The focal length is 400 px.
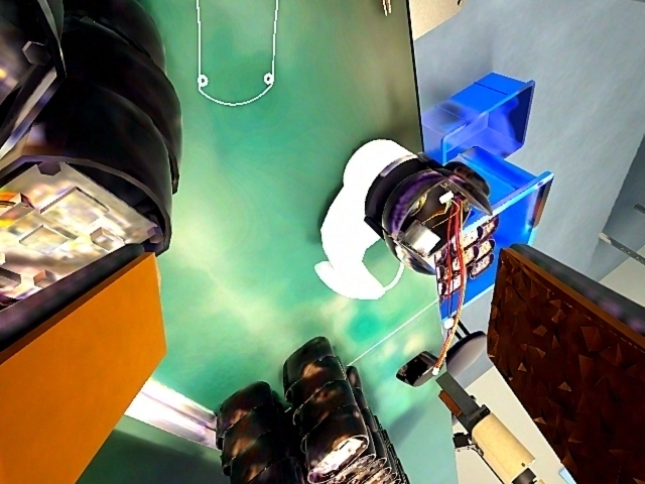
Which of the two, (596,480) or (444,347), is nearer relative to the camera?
(596,480)

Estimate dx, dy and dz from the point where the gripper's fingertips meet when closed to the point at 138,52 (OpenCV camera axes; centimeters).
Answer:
(-7.5, -9.0, 7.4)

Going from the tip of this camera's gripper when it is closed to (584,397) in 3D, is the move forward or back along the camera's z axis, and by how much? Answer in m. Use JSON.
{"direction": "back", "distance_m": 0.032}

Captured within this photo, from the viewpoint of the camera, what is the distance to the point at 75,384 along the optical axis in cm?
5.8

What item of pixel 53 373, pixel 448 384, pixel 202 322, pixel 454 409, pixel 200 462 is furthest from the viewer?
pixel 454 409

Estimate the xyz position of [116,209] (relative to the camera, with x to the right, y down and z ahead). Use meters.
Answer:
(-0.073, -0.012, 0.143)

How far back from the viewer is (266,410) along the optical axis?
1.614 ft

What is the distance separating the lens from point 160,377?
414 millimetres

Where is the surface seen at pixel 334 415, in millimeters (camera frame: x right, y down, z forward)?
(13, 195, 450)

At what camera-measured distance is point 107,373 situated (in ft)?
0.218

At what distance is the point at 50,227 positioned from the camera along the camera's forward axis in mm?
135

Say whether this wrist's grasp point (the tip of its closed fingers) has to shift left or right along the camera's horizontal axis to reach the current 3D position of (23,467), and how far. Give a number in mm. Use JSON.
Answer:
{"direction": "left", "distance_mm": 37}

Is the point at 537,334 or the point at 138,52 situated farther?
the point at 138,52

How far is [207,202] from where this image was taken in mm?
316

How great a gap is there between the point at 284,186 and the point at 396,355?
47.4 cm

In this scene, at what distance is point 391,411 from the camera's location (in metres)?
0.900

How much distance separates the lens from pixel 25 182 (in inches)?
4.72

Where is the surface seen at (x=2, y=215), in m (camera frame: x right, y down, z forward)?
(-0.096, -0.008, 0.120)

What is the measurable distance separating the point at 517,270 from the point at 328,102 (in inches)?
10.68

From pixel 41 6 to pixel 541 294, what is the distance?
0.137m

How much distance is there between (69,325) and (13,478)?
0.061 feet

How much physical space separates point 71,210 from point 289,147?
212 mm

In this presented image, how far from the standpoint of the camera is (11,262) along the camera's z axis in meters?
0.138

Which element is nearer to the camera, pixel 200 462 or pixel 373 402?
pixel 200 462

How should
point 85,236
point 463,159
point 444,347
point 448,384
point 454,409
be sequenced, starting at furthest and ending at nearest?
1. point 463,159
2. point 454,409
3. point 448,384
4. point 444,347
5. point 85,236

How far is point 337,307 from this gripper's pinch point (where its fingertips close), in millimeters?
429

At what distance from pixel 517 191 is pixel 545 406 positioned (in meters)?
0.834
